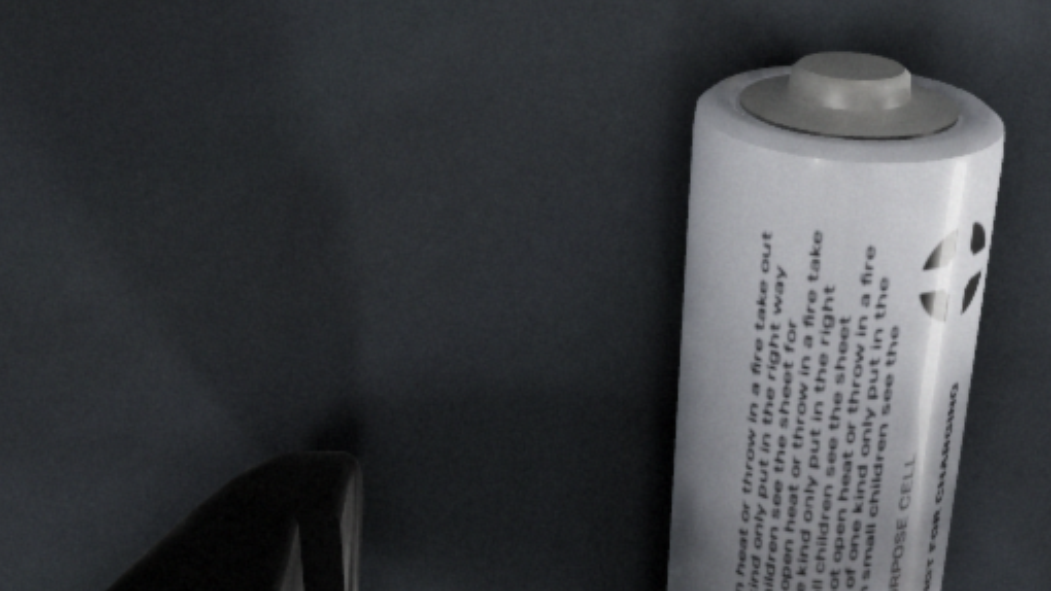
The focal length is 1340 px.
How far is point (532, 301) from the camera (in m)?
0.07
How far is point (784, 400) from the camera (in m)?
0.06
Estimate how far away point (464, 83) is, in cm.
6.9
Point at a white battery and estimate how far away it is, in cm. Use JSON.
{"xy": [837, 157], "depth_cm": 5.7}
